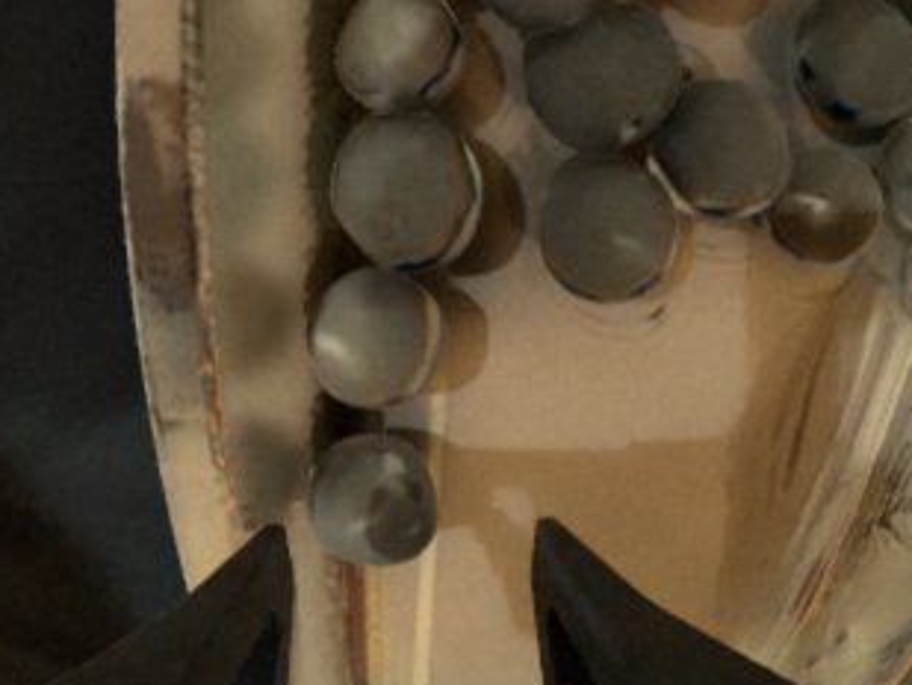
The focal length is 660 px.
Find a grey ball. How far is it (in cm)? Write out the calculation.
Location: (367, 509)
Endpoints: (373, 434), (373, 566)
Apparent size = 566 - 434 = 132 px
Actual size ≈ 2.9 cm
Depth = focal length × actual size / apparent size = 660 × 2.9 / 132 = 14.5 cm
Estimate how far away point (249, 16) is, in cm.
9.4
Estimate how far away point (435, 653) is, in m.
0.195
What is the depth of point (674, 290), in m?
0.146
